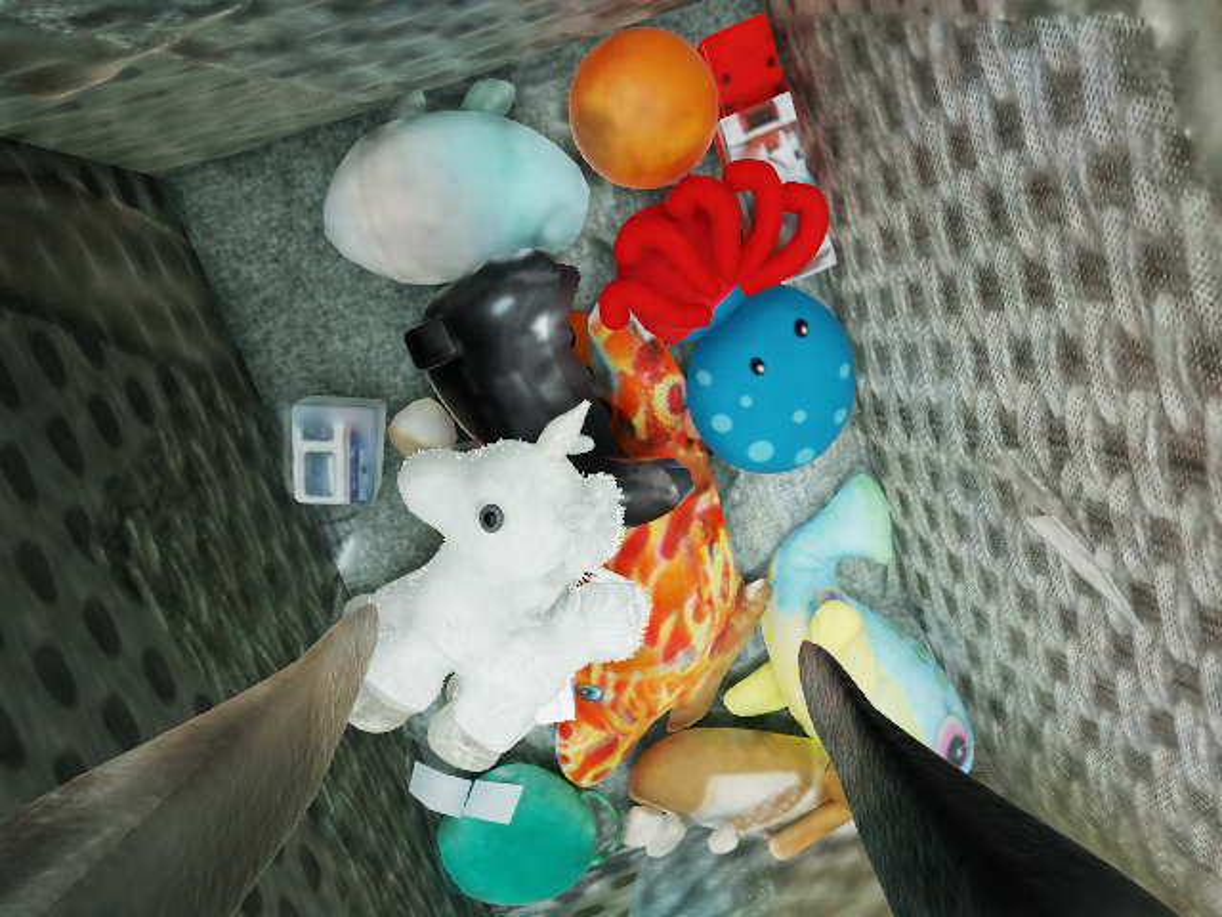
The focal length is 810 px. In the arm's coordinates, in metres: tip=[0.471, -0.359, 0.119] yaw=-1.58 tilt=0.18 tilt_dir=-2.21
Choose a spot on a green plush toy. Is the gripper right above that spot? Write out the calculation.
Green plush toy: pixel (499, 845)
Going straight down, the gripper lands at: (539, 478)
Gap right in the image ≈ -0.022 m
Gap up in the image ≈ -0.226 m
Image right, in the arm's axes = (cos(yaw), sin(yaw)) = (cos(-1.58), sin(-1.58)) = (-0.009, -1.000)
Image up, in the arm's axes = (-sin(yaw), cos(yaw)) = (1.000, -0.009)
Move = gap right × image right + gap up × image up = -0.022 × (-0.009, -1.000) + (-0.226) × (1.000, -0.009) = (-0.226, 0.024) m
Goal = tip + move = (0.471, -0.359) + (-0.226, 0.024) = (0.245, -0.335) m
Length of the move = √((-0.226)² + 0.024²) = 0.227 m
Lined up (within 0.02 m)? 0.227 ≥ 0.02, so no
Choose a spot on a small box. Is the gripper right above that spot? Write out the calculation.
Small box: pixel (350, 457)
Going straight down, the gripper lands at: (539, 478)
Gap right in the image ≈ -0.091 m
Gap up in the image ≈ -0.005 m (measured in the arm's xy plane; from this camera angle, the point appears above the landing spot)
Image right, in the arm's axes = (cos(yaw), sin(yaw)) = (cos(-1.58), sin(-1.58)) = (-0.009, -1.000)
Image up, in the arm's axes = (-sin(yaw), cos(yaw)) = (1.000, -0.009)
Move = gap right × image right + gap up × image up = -0.091 × (-0.009, -1.000) + (-0.005) × (1.000, -0.009) = (-0.004, 0.091) m
Goal = tip + move = (0.471, -0.359) + (-0.004, 0.091) = (0.467, -0.268) m
Length of the move = √((-0.004)² + 0.091²) = 0.091 m
Lined up (within 0.02 m)? 0.091 ≥ 0.02, so no
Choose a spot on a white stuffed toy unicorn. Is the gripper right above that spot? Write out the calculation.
White stuffed toy unicorn: pixel (514, 595)
Going straight down, the gripper lands at: (539, 478)
Gap right in the image ≈ -0.011 m
Gap up in the image ≈ -0.064 m
Image right, in the arm's axes = (cos(yaw), sin(yaw)) = (cos(-1.58), sin(-1.58)) = (-0.009, -1.000)
Image up, in the arm's axes = (-sin(yaw), cos(yaw)) = (1.000, -0.009)
Move = gap right × image right + gap up × image up = -0.011 × (-0.009, -1.000) + (-0.064) × (1.000, -0.009) = (-0.064, 0.012) m
Goal = tip + move = (0.471, -0.359) + (-0.064, 0.012) = (0.407, -0.347) m
Length of the move = √((-0.064)² + 0.012²) = 0.065 m
Lined up (within 0.02 m)? 0.065 ≥ 0.02, so no
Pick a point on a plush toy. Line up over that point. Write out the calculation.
Plush toy: pixel (401, 199)
Going straight down, the gripper lands at: (539, 478)
Gap right in the image ≈ -0.058 m
Gap up in the image ≈ 0.119 m
Image right, in the arm's axes = (cos(yaw), sin(yaw)) = (cos(-1.58), sin(-1.58)) = (-0.009, -1.000)
Image up, in the arm's axes = (-sin(yaw), cos(yaw)) = (1.000, -0.009)
Move = gap right × image right + gap up × image up = -0.058 × (-0.009, -1.000) + 0.119 × (1.000, -0.009) = (0.120, 0.057) m
Goal = tip + move = (0.471, -0.359) + (0.120, 0.057) = (0.591, -0.302) m
Length of the move = √(0.120² + 0.057²) = 0.133 m
Lined up before moving (within 0.02 m)? 0.133 ≥ 0.02, so no
